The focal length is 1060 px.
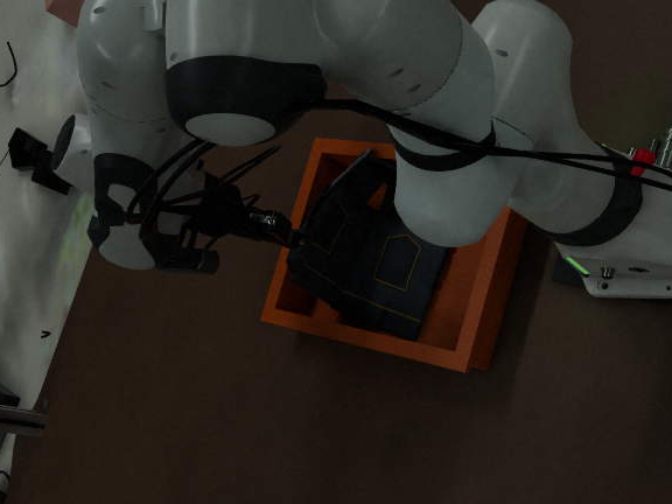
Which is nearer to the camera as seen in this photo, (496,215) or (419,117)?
(419,117)

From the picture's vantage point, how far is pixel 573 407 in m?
1.29

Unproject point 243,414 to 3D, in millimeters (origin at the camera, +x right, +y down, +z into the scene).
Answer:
(-141, 248, 1609)

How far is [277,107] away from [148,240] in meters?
0.37

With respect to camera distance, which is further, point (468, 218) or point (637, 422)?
point (637, 422)

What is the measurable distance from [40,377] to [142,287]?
0.30 m

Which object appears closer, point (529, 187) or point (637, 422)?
point (529, 187)

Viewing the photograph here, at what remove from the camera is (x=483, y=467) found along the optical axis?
133.9 centimetres

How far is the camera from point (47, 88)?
2.21m

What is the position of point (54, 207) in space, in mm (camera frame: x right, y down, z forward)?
(-558, -89, 2078)

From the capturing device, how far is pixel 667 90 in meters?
1.33

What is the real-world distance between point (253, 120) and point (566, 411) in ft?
2.24

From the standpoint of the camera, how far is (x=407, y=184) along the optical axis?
1015 millimetres

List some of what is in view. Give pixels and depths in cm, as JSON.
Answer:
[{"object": "denim trousers", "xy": [376, 292], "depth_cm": 150.0}]

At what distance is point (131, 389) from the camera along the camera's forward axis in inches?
70.03

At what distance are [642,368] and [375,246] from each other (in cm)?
42.7

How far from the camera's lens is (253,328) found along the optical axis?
5.400ft

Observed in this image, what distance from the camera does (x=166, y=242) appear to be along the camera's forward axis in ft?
3.72
